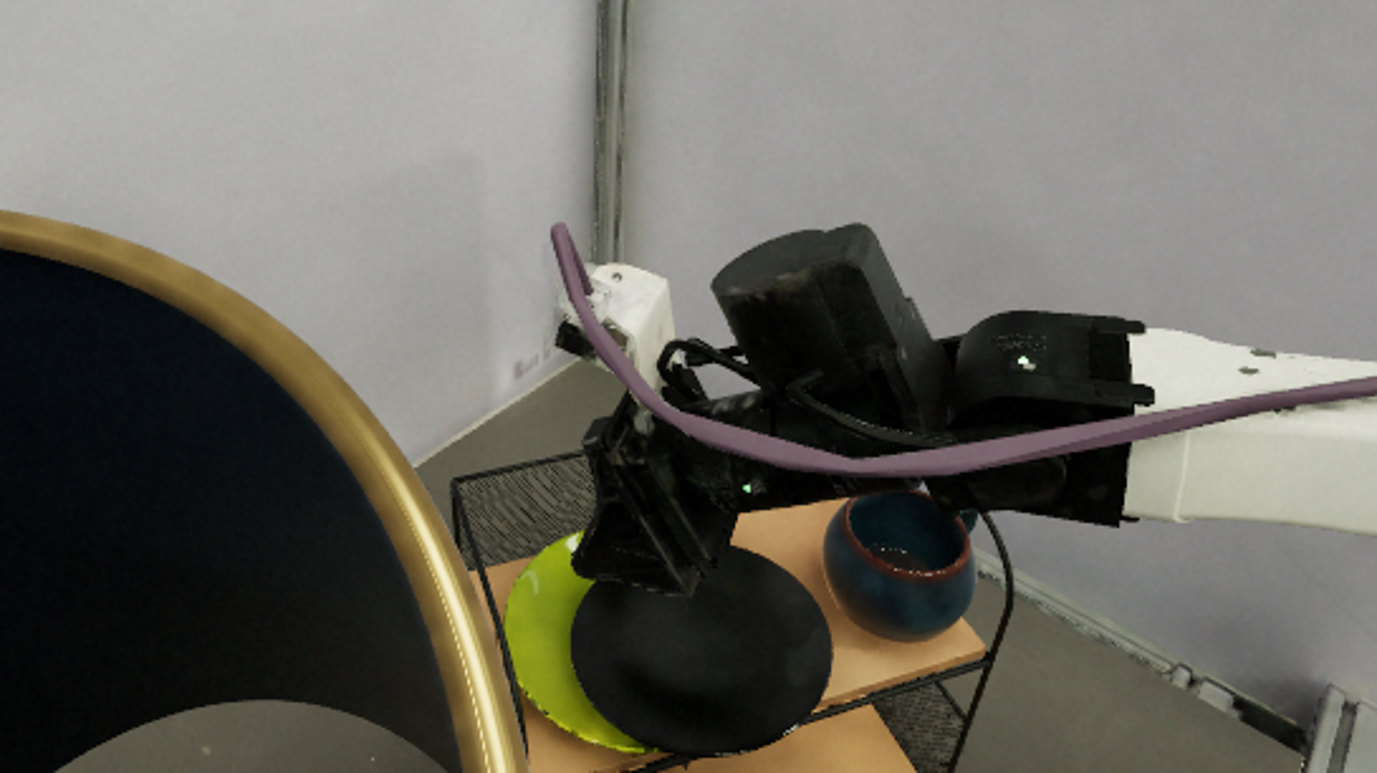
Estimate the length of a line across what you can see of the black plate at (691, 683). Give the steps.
True span: about 14.4 cm
Edge pixels: (584, 690), (828, 625)
Span in pixels = sqrt((828 - 584)^2 + (690 - 625)^2) = 253 px
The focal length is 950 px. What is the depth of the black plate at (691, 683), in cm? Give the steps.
Depth = focal length * true span / span in pixels = 950 * 14.4 / 253 = 54.1 cm
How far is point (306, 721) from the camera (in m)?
0.714
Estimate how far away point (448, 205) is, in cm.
89.8
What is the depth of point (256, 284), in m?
0.768
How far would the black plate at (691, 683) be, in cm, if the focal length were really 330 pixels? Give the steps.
Depth = focal length * true span / span in pixels = 330 * 14.4 / 253 = 18.8 cm
